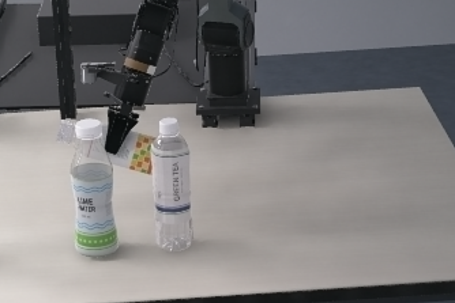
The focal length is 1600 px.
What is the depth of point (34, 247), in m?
2.656
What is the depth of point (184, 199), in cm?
257.4
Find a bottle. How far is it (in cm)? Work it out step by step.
Pixel: (93, 242)
Edge pixels: (90, 137), (97, 256)
Apparent span = √((97 - 90)² + (256 - 137)²) = 119 px
Physical span ≈ 20.2 cm
Depth = focal length × physical span / apparent span = 1600 × 20.2 / 119 = 271.6 cm
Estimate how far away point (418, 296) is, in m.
2.552
